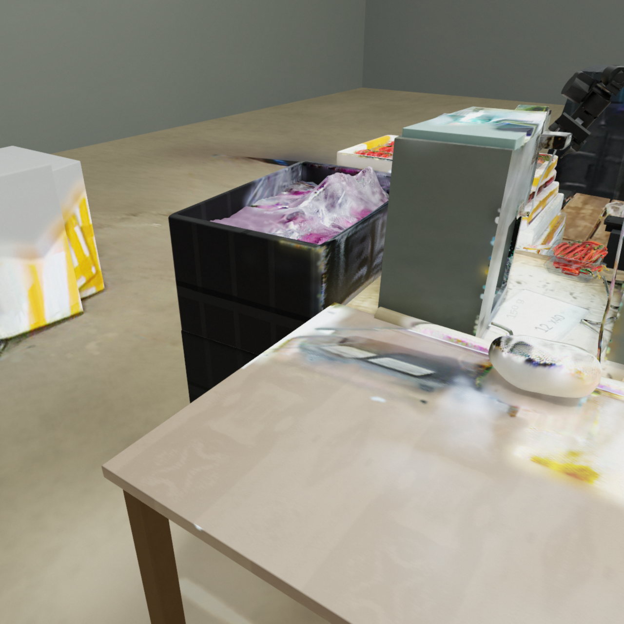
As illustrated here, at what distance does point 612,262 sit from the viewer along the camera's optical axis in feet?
5.628

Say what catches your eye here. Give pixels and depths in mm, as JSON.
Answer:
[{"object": "chili tray", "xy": [572, 273], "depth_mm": 1381}, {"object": "grey machine", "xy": [460, 228], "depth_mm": 1001}]

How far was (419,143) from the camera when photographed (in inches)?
38.19

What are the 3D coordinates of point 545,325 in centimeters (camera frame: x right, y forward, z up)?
(48.5, 119.1, -2.9)

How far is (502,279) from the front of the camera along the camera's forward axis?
4.276 ft

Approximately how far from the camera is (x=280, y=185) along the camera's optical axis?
1.646 metres

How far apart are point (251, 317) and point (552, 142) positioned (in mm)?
722

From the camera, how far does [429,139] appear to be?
97.2cm

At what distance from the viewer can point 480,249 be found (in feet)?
3.284

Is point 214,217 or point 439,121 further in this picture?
point 214,217

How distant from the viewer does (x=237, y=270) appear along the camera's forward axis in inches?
48.91

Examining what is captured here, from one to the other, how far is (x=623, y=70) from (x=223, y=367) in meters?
1.280

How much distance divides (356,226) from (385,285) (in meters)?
0.180

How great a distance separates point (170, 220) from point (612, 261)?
129.0 centimetres

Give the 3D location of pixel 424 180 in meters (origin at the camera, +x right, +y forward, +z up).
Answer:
(0.195, 0.994, 0.228)

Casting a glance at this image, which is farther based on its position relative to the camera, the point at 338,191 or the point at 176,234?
the point at 338,191

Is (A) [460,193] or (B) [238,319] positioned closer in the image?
(A) [460,193]

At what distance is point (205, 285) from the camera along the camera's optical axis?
51.60 inches
